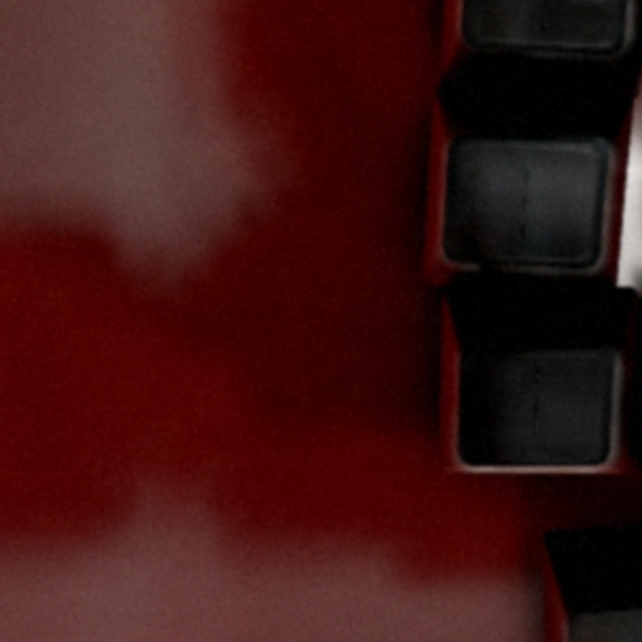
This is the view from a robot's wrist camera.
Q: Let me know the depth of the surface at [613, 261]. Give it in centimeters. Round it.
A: approx. 13 cm
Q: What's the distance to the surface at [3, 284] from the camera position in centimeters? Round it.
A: approx. 14 cm
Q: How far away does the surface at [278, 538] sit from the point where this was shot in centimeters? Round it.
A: approx. 14 cm
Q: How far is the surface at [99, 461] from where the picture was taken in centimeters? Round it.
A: approx. 14 cm
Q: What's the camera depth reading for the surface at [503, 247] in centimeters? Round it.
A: approx. 12 cm
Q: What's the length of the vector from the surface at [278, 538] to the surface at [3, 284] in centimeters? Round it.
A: approx. 4 cm
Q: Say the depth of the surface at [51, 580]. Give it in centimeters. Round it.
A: approx. 14 cm
